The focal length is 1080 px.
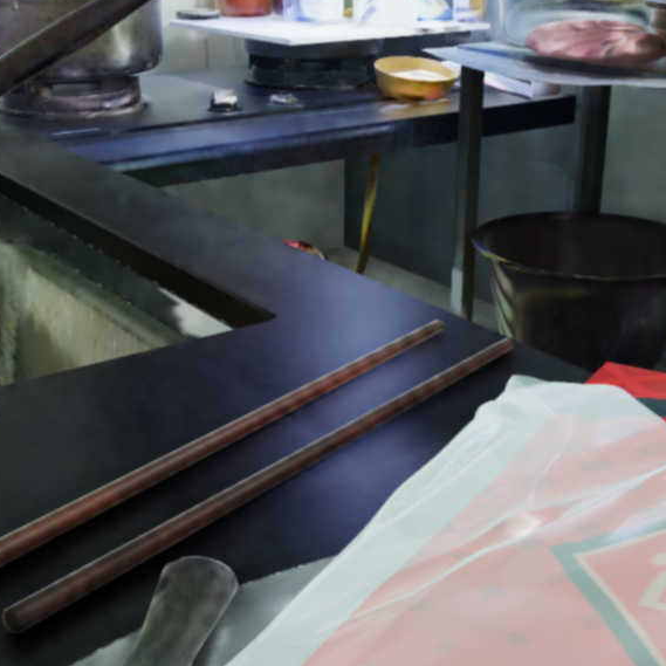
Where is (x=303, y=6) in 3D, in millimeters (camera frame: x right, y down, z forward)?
(-47, -522, 1726)

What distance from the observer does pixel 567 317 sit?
4.657 ft

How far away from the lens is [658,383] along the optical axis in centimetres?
32.6

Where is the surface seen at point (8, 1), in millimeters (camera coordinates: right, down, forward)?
(-411, -420, 1365)

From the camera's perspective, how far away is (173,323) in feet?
1.95

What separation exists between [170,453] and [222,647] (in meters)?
0.10

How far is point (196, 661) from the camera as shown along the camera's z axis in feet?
0.84

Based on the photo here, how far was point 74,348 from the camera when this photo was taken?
65.7 cm

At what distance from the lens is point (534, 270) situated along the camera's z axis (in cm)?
138.9

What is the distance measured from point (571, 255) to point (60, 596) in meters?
1.46

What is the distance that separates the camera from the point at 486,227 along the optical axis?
1.58 metres

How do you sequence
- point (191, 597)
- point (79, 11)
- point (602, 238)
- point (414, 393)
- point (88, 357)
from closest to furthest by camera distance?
point (191, 597)
point (414, 393)
point (88, 357)
point (79, 11)
point (602, 238)

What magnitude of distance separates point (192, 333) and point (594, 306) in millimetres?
916

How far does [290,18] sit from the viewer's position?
1.75 metres

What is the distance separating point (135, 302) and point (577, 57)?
83.0cm

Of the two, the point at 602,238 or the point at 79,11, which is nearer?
the point at 79,11

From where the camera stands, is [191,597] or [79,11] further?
[79,11]

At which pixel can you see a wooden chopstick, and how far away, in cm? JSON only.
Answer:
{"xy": [210, 510], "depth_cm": 31.3}
